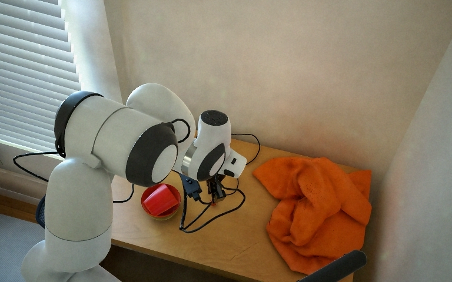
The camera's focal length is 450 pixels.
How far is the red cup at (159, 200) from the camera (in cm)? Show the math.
True size ≈ 8.4 cm
Endpoints: (148, 209), (171, 192)
Size in the image = √((171 - 148)² + (209 - 192)²) = 29 px
Distance = focal length · true size / size in the image = 450 · 8.4 / 29 = 130.3 cm
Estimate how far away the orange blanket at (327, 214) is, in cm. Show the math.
True size ≈ 29.4 cm
Endpoints: (271, 216), (370, 214)
Size in the image = √((370 - 271)² + (216 - 214)²) = 99 px
Distance = focal length · true size / size in the image = 450 · 29.4 / 99 = 133.6 cm
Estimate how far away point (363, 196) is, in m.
1.375
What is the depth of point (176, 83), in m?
1.550
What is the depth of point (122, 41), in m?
1.439
